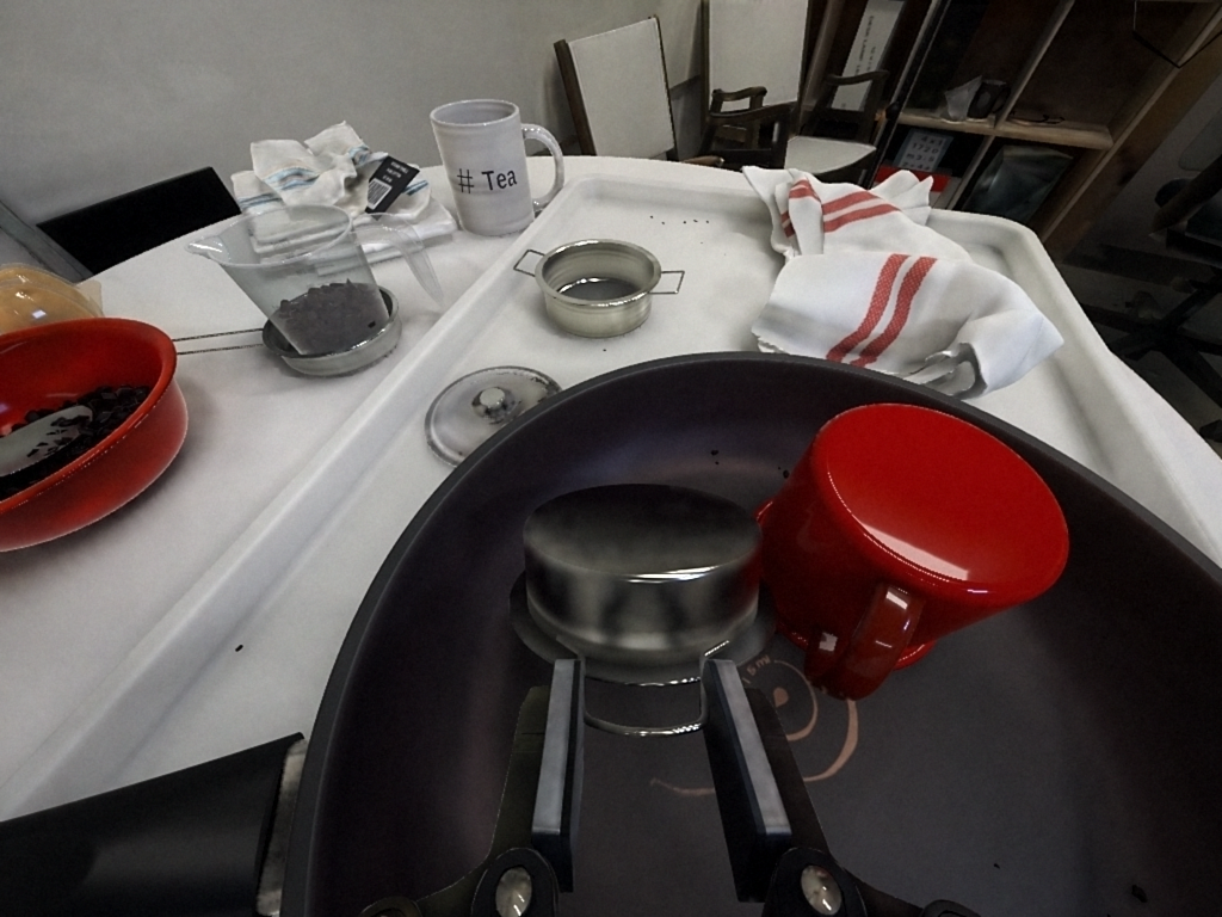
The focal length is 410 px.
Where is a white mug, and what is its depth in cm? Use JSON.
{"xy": [467, 128], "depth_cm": 35.9}
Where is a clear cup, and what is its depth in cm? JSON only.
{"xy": [312, 303], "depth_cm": 26.2}
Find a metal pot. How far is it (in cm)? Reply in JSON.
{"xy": [655, 545], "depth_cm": 12.6}
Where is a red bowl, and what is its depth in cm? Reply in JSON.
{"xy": [134, 361], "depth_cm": 26.7}
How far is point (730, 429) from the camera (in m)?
0.242
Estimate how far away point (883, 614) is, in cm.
12.2
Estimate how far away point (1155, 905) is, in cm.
13.2
